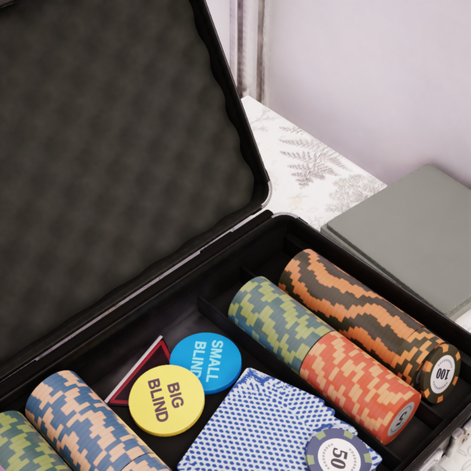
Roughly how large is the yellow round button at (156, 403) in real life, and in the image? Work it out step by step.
Real size ≈ 4.9 cm
Endpoints: (130, 412), (203, 388)
Size in pixels = √((203 − 130)² + (412 − 388)²) = 77 px
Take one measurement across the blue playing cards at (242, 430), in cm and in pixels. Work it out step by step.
Real size ≈ 5.7 cm
Endpoints: (214, 413), (291, 459)
Size in pixels = √((291 − 214)² + (459 − 413)²) = 90 px
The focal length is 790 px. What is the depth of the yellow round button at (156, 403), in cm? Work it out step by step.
Distance from the camera = focal length × real size / size in pixels = 790 × 4.9 / 77 = 50.3 cm
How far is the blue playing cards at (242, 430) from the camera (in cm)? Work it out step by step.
Distance from the camera = focal length × real size / size in pixels = 790 × 5.7 / 90 = 50.0 cm
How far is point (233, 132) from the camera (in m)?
0.599
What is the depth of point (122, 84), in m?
0.539
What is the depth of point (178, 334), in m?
0.564
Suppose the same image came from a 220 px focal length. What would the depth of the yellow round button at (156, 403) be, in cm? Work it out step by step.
Distance from the camera = focal length × real size / size in pixels = 220 × 4.9 / 77 = 14.0 cm
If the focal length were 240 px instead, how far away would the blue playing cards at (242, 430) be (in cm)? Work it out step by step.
Distance from the camera = focal length × real size / size in pixels = 240 × 5.7 / 90 = 15.2 cm
